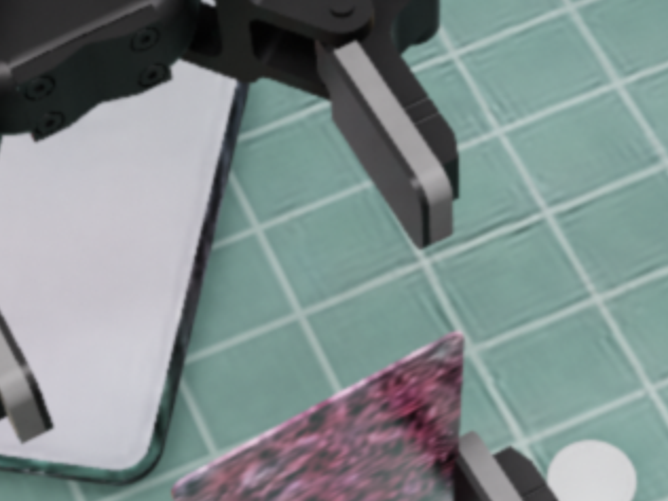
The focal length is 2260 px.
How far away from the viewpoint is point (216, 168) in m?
0.811

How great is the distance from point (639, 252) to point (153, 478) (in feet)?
0.610

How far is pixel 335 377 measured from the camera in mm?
769

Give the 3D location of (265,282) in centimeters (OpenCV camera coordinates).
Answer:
(-2.4, 1.1, 79.0)

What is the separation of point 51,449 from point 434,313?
0.457 feet

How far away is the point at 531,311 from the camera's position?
0.778 metres

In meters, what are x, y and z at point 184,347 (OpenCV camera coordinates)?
(-0.051, 0.033, 0.773)

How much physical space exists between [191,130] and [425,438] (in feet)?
1.369

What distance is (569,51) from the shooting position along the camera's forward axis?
835 millimetres

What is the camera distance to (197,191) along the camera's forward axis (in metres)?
0.807

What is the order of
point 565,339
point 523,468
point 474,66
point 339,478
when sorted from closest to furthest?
point 339,478
point 523,468
point 565,339
point 474,66

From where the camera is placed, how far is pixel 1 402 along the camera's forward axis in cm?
41.2

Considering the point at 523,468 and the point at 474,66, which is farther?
the point at 474,66

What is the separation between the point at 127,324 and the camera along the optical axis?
779mm

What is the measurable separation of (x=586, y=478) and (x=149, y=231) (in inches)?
7.03

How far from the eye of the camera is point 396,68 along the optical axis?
43.6 centimetres

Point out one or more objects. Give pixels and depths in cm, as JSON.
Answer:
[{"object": "white disc", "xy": [586, 483], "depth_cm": 73.9}]
